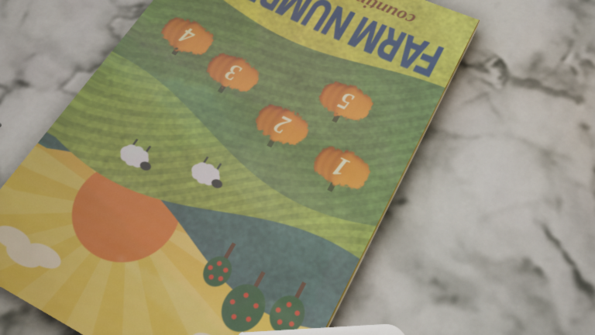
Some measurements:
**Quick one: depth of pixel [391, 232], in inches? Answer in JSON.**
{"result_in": 9.1}

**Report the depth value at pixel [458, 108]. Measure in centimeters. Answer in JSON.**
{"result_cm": 25.2}

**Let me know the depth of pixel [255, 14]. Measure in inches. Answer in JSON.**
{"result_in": 10.5}

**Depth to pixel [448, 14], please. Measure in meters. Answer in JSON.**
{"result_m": 0.265}

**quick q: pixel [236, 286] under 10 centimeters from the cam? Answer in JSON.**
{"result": false}

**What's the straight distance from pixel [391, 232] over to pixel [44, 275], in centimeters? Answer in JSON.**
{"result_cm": 12.8}

